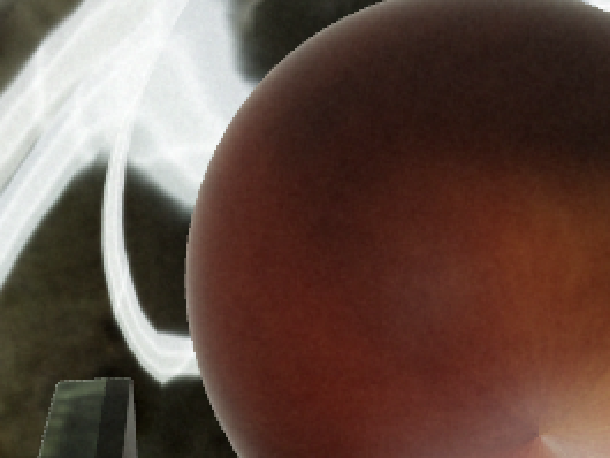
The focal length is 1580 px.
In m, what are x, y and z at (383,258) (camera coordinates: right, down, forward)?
(0.007, 0.003, 0.145)

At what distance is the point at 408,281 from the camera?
14.4 cm

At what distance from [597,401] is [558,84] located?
0.030m

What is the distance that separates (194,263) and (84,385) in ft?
0.066

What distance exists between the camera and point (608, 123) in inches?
5.80

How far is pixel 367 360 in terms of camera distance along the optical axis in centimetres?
14.6

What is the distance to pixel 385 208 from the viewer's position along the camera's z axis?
0.480 ft

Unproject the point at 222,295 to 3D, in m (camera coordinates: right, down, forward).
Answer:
(-0.008, 0.007, 0.159)

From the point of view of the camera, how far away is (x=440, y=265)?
14.4 centimetres

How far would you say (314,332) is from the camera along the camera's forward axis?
0.489ft

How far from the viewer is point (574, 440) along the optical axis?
146mm

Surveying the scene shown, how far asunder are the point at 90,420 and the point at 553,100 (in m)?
0.052

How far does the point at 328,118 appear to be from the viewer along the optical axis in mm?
153

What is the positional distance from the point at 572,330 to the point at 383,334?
0.056ft
